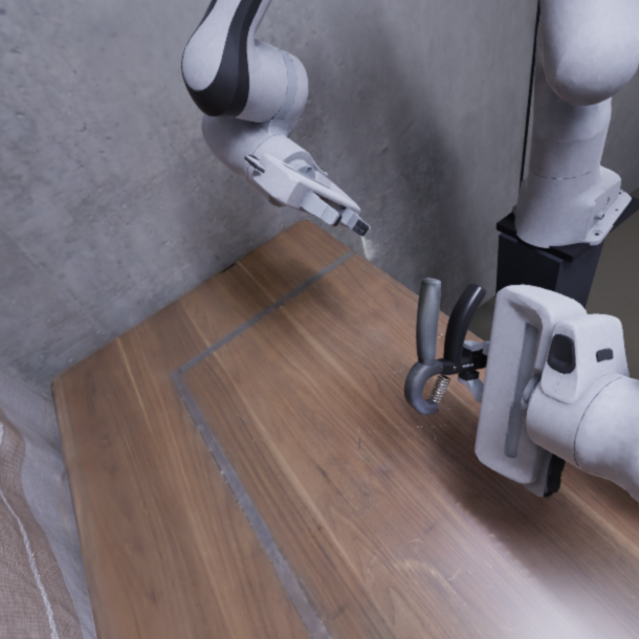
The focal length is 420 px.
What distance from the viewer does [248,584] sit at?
1.891 ft

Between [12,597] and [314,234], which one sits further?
[314,234]

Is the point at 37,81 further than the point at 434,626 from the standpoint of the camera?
Yes

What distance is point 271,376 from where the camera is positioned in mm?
805

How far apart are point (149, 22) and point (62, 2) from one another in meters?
0.133

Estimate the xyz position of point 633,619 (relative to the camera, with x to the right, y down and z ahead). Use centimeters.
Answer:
(33.8, 32.3, 45.4)

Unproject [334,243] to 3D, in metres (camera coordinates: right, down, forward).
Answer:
(0.036, -0.183, 1.023)

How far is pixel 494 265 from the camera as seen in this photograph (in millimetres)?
1762

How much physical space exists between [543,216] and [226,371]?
2.206 ft

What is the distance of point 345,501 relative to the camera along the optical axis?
616mm

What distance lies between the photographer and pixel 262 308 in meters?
0.940

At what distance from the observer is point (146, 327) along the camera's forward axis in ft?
3.305

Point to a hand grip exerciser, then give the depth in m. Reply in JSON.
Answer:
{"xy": [414, 386], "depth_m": 0.460}

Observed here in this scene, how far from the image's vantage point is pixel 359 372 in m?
0.758

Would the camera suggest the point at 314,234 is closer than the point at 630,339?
Yes

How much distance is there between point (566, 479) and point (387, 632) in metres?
0.300

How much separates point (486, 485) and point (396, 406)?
6.90 inches

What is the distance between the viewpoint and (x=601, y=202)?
782 mm
